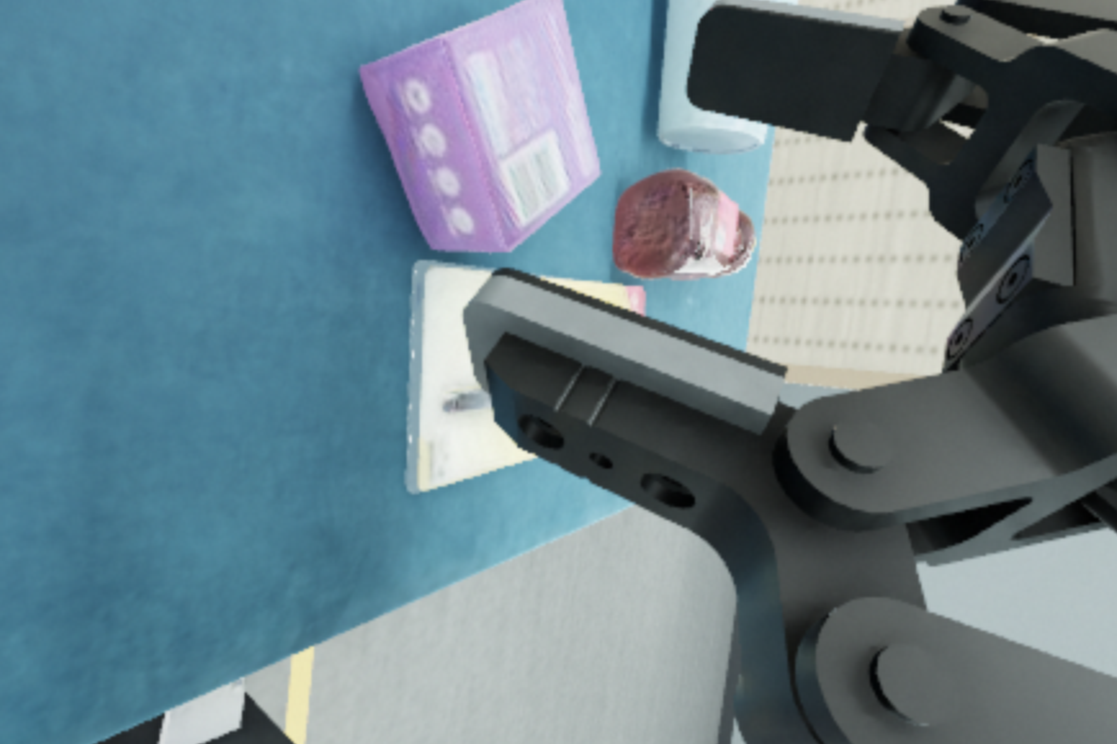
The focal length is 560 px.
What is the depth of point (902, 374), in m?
0.70
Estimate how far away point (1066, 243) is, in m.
0.07
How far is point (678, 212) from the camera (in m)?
0.31
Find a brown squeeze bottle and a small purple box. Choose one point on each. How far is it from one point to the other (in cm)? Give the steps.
Brown squeeze bottle: pixel (657, 243), depth: about 31.7 cm
Small purple box: pixel (503, 155), depth: about 18.8 cm
Offset in the image plane: about 8.3 cm
Depth offset = 31.7 - 18.8 = 12.9 cm
Distance = sqrt(offset in the image plane^2 + depth offset^2) = sqrt(8.3^2 + 12.9^2) = 15.3 cm
